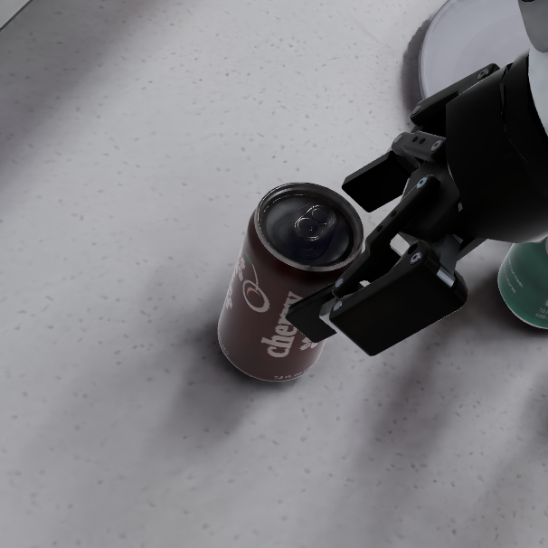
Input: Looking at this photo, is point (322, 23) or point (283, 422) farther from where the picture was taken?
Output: Point (322, 23) sits farther back.
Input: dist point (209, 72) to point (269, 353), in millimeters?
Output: It comes to 234mm.
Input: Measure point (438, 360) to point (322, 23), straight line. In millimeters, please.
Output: They're about 267mm apart.
